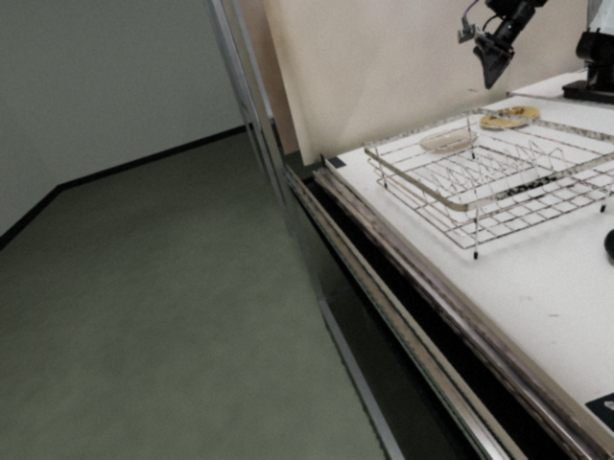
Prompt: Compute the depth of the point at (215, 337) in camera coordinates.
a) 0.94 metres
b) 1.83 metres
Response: b

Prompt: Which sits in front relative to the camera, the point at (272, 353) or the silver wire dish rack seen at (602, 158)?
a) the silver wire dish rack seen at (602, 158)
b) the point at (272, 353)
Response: a

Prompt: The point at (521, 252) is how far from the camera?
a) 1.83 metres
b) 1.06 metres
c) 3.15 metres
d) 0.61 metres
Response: d

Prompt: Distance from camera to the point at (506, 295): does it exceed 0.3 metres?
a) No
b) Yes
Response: b

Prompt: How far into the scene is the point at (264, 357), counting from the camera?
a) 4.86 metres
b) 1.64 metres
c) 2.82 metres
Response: b

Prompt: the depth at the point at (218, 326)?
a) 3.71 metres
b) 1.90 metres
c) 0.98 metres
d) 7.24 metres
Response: b

